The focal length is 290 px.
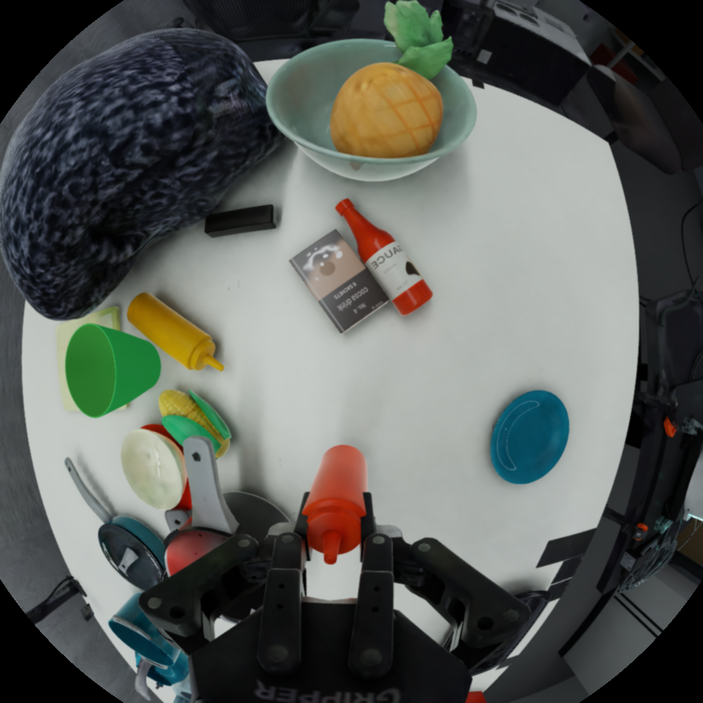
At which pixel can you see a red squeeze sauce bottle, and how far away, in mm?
[335,479], 146 mm

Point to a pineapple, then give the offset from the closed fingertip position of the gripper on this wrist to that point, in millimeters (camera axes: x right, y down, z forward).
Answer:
(403, 101), offset (41, -251, -11)

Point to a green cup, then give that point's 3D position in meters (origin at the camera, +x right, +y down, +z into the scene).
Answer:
(97, 382), at (-0.244, 0.029, 0.201)

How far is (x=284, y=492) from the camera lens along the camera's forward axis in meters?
0.25

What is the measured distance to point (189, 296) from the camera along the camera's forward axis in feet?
0.80

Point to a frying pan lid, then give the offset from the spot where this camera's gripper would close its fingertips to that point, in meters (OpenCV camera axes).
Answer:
(136,555), offset (-0.258, 0.165, 0.075)

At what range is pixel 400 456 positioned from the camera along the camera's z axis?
25.1 centimetres

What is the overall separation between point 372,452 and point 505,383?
0.14 m

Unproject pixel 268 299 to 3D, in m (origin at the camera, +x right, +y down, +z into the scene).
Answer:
(-0.074, -0.046, 0.246)

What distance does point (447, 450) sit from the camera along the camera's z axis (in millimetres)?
251

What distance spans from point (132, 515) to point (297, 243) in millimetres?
382

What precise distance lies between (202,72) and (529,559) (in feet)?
1.92

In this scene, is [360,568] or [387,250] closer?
[387,250]

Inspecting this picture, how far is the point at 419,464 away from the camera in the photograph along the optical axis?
25.1 cm

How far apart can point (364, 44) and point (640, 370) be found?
1.65 m

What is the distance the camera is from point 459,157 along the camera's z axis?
24.4 cm

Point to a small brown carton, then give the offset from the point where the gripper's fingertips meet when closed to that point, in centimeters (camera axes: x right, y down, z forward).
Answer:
(337, 285), offset (-0.4, -14.0, 7.8)

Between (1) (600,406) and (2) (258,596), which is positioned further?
(1) (600,406)

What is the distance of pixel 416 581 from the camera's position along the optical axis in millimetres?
93

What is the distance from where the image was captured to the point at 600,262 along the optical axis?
0.25 meters

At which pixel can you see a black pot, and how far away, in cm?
[257, 513], 21.3 cm

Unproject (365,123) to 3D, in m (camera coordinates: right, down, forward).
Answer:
(0.010, -0.155, 0.153)

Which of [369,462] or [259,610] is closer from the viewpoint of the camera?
[259,610]
